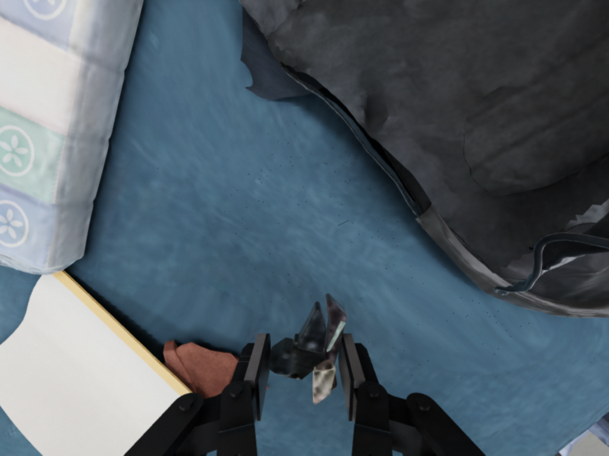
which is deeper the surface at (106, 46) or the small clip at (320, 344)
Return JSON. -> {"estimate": "surface at (106, 46)"}
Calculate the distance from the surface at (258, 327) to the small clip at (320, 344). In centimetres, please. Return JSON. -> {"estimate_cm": 12.1}
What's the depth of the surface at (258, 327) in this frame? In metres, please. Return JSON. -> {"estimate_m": 0.248}
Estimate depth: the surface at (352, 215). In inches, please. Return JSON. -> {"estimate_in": 8.6}
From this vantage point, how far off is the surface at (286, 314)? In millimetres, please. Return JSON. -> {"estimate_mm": 243}
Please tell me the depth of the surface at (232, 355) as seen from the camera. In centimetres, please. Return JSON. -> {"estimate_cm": 24.5}
